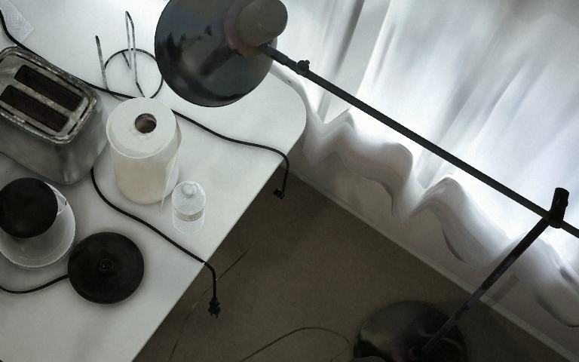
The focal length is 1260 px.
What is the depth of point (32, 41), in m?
2.61
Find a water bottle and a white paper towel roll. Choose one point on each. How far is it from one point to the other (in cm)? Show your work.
Water bottle: pixel (189, 222), depth ~ 241.9 cm
White paper towel roll: pixel (153, 177), depth ~ 238.8 cm
Offset across the image ~ 10.8 cm
Depth offset = 241.9 - 238.8 = 3.1 cm
Straight-line distance = sqrt(offset across the image**2 + depth offset**2) = sqrt(10.8**2 + 3.1**2) = 11.2 cm
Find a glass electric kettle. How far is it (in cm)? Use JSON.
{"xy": [41, 216], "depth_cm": 228.8}
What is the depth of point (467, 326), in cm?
326.3
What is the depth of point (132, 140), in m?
2.26
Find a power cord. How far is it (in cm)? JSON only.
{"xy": [20, 292], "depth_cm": 242.0}
